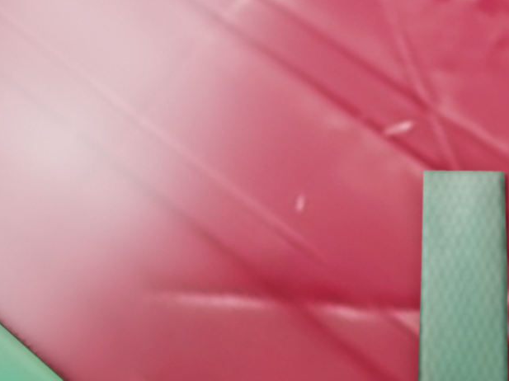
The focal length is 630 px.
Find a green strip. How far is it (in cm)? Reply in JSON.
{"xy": [478, 205], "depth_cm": 12.2}
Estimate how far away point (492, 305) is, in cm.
11.7
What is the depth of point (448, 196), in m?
0.123
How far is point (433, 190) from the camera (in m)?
0.124
